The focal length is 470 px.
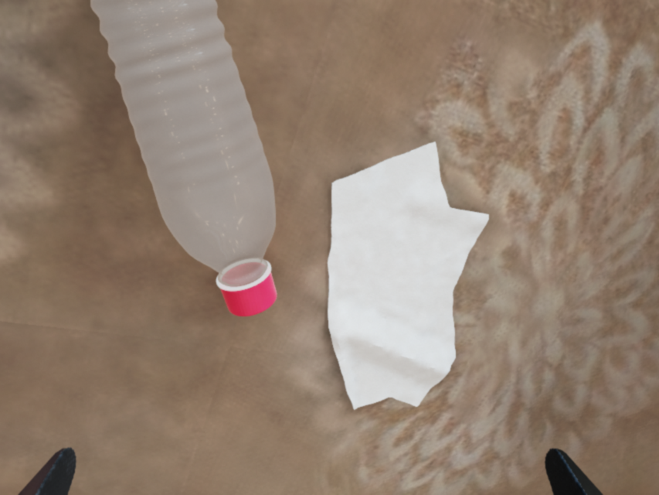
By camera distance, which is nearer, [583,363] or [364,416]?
[364,416]

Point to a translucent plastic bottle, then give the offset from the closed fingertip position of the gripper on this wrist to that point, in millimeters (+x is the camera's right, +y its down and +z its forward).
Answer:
(219, 226), offset (-49, -47, 116)

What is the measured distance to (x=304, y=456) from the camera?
0.40m

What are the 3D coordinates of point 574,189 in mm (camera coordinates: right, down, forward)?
(184, -44, 361)

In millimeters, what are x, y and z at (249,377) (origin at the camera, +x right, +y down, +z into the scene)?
(-60, 97, 349)

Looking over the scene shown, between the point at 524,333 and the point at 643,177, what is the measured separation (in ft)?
0.51

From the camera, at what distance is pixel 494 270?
1.224ft

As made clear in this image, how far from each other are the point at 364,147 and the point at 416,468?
32.3 cm

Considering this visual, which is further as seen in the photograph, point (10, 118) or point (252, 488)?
point (252, 488)

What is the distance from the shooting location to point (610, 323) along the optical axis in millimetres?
444

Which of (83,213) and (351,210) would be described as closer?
(83,213)

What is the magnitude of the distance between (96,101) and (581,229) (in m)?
0.36

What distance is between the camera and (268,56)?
257 mm

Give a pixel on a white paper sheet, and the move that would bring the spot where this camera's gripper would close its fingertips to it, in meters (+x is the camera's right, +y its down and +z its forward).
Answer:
(402, 233), offset (0.055, -0.047, 0.221)

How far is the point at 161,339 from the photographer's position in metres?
0.31

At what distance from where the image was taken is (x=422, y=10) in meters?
0.27

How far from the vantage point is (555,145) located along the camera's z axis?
339mm

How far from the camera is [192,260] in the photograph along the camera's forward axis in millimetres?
295

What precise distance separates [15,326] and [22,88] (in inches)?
5.59
